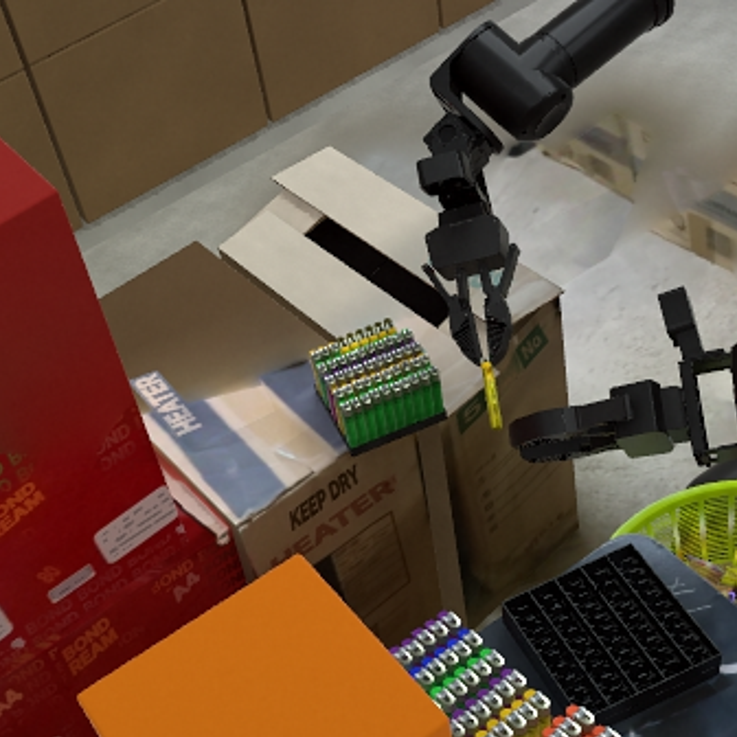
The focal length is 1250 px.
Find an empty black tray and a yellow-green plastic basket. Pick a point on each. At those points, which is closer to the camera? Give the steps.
Empty black tray: at (597, 562), depth ≈ 102.5 cm
Yellow-green plastic basket: at (698, 494), depth ≈ 139.5 cm
Compare the depths: 102.5 < 139.5
Closer to the camera: empty black tray
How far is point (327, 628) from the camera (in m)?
0.675
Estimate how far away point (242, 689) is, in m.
0.660
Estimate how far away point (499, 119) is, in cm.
135.0
